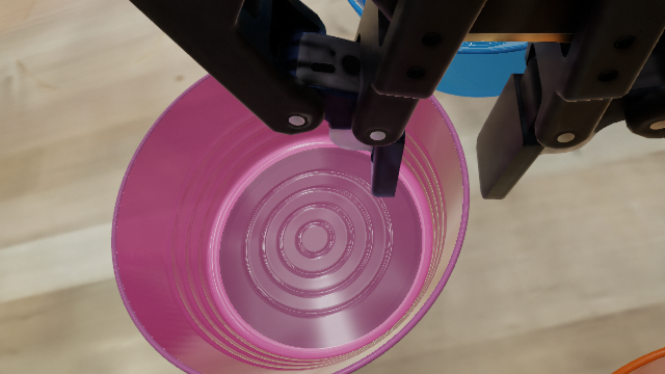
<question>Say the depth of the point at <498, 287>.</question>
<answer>19.2 centimeters.</answer>
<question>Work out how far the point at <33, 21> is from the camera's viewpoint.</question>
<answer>31.2 centimeters.</answer>
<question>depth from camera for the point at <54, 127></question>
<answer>27.4 centimeters.</answer>
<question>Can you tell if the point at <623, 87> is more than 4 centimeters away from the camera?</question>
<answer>Yep.</answer>
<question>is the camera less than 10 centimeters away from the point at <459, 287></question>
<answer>Nope.</answer>
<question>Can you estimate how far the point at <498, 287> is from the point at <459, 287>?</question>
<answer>1.3 centimeters.</answer>
